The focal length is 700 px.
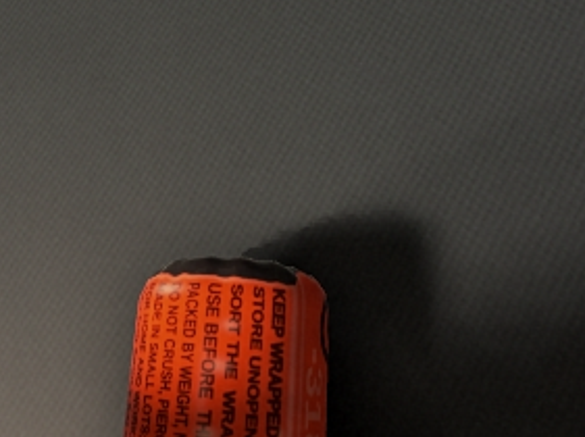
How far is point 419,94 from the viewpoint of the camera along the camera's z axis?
0.288ft

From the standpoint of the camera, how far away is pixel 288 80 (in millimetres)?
91

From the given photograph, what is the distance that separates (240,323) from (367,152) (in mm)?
32

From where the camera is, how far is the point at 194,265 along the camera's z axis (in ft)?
0.22

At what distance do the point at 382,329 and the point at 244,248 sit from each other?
1.8cm

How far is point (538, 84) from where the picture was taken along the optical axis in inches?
3.39

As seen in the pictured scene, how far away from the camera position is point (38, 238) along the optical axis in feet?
0.30

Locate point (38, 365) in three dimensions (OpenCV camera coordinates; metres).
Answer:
(-0.031, 0.018, 0.086)

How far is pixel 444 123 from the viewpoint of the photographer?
86mm

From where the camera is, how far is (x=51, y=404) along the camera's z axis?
0.09m

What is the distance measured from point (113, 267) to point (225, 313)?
0.094ft

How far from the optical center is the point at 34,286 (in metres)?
0.09

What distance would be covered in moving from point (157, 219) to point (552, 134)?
48mm

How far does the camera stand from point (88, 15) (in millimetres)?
98

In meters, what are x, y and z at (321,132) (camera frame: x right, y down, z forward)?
(0.003, -0.011, 0.088)

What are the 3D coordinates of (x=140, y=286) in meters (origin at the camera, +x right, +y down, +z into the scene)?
(-0.019, 0.008, 0.087)
